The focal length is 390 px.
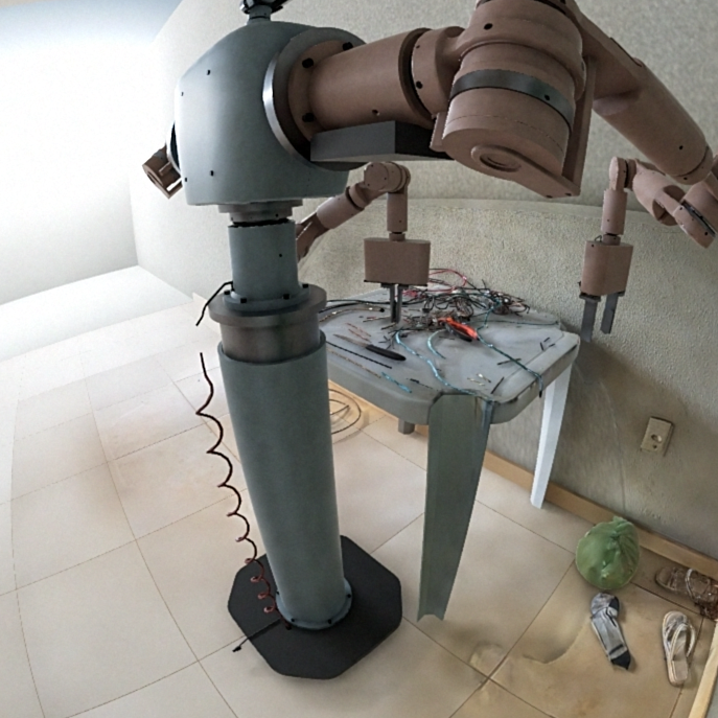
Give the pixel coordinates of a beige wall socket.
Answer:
[654,438]

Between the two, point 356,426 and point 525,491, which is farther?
point 356,426

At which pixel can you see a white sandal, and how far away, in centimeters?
(674, 619), 68.5 centimeters

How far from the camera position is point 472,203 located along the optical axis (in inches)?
46.68

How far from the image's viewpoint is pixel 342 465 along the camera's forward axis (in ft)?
5.04

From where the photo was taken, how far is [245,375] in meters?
0.54

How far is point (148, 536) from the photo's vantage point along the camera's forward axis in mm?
1148

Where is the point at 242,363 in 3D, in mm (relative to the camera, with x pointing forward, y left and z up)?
(540, 165, -6)

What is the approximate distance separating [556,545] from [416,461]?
657mm

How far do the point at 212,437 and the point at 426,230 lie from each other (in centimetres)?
129.0

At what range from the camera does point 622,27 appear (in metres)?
0.60

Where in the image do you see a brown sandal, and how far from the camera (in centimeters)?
(668,575), 85.3 centimeters

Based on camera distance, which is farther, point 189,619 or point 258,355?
point 189,619

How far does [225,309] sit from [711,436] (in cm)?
126.3

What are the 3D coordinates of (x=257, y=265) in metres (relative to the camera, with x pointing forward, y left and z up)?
(0.509, 0.139, 0.126)

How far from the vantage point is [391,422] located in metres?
1.80

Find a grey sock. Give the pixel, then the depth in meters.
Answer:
(604, 622), 0.786 meters

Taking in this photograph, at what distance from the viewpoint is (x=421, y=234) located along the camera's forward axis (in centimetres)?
139.1

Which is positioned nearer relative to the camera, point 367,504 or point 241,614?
point 241,614

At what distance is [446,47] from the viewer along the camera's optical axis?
21.0 centimetres

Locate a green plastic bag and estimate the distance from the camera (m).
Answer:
(605,562), 0.899 m

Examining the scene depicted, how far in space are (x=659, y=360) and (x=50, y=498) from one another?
2.28 metres
